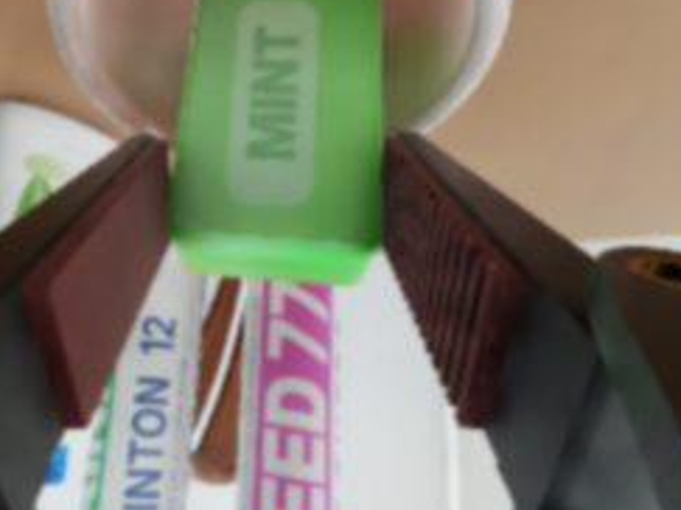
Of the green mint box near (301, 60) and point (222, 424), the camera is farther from point (222, 424).
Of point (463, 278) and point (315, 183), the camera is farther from point (315, 183).
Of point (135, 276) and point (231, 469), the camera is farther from point (231, 469).
